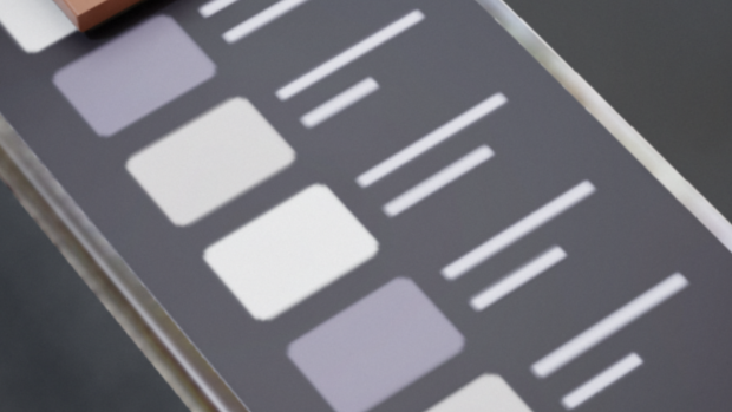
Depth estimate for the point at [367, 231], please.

0.426 meters

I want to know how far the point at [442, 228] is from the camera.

0.425 meters

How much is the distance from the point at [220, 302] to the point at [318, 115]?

0.038 meters

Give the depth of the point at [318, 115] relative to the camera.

0.440 meters

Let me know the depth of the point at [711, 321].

0.412 meters

